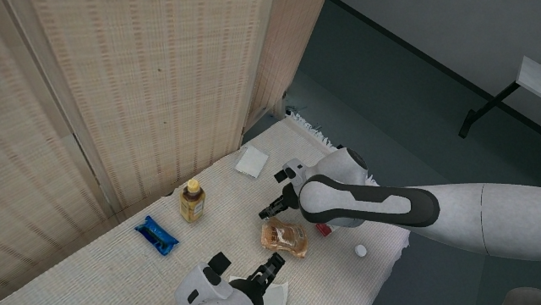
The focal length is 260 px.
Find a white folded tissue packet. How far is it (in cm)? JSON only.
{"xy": [256, 158], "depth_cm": 104.7}
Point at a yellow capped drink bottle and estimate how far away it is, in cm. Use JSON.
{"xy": [191, 204], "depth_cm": 71.6}
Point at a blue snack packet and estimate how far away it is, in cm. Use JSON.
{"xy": [162, 237], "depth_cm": 76.0}
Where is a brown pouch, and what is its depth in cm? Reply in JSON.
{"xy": [281, 241], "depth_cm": 77.1}
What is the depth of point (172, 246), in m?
0.77
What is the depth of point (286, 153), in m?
1.11
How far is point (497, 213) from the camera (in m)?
0.36
